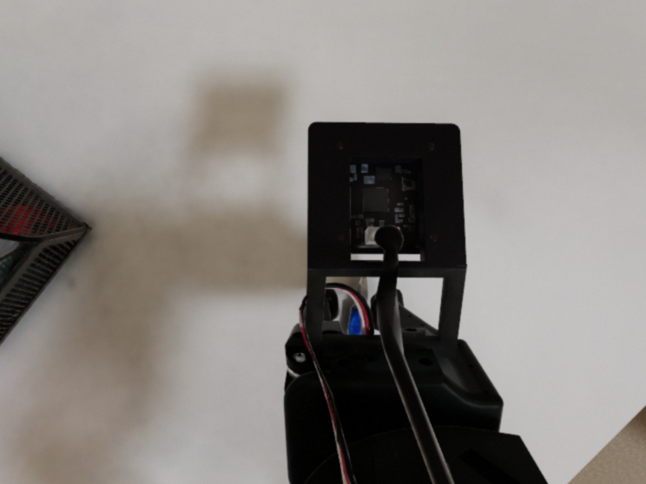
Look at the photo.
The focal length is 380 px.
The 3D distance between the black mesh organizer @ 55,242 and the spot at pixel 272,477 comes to 19.0 centimetres.
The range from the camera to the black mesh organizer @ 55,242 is 18.8 centimetres.
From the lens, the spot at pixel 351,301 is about 22.9 centimetres away.
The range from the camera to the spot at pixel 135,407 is 23.6 centimetres.
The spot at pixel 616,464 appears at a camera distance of 111.0 centimetres.
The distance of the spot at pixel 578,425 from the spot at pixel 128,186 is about 31.6 centimetres.
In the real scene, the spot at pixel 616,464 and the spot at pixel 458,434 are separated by 143.1 centimetres, point to point.
